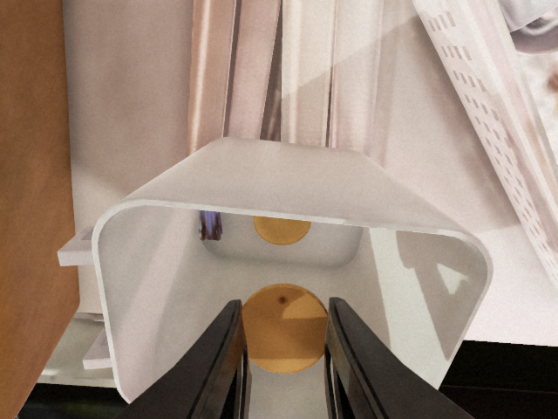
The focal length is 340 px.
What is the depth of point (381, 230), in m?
0.14
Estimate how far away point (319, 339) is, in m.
0.10
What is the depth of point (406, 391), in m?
0.06
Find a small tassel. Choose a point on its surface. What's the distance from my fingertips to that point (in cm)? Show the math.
Where the fingertips would meet: pixel (283, 318), depth ~ 9.8 cm
Small tassel: pixel (207, 223), depth ~ 15.3 cm
Ahead = object depth - fingertip depth = 15.3 - 9.8 = 5.5 cm
Right of the fingertips ~ -3.3 cm
Down from the fingertips ~ -2.5 cm
Total distance = sqrt(ahead**2 + right**2 + down**2) = sqrt(5.5**2 + (-3.3)**2 + (-2.5)**2) = 6.9 cm
